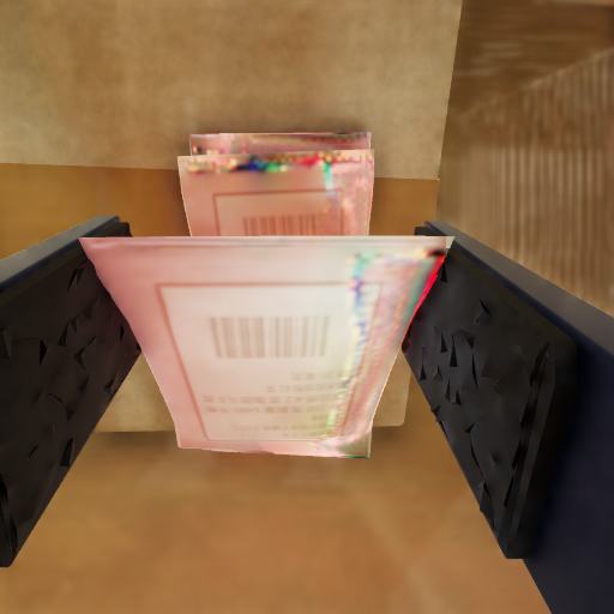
Query: How far does the flat pink packet located at (271,342) sit from the spot at (342,247)?
Result: 2.2 cm
Query: How far does the spot at (440,295) sit from the spot at (25,559)?
Result: 13.0 cm
Query: How far does the spot at (397,222) sit from the spot at (307,440)?
Result: 7.0 cm
Query: How far does the spot at (609,304) sit from the spot at (462,264)?
Result: 19.7 cm
Query: Is the spot at (25,559) or the spot at (440,295) the nearer one?
Result: the spot at (440,295)
Query: Let me know the depth of the flat pink packet located at (271,342).
Result: 8.1 cm
Query: Depth-wise, the spot at (462,264) or the spot at (609,304): which comes first?
Result: the spot at (462,264)
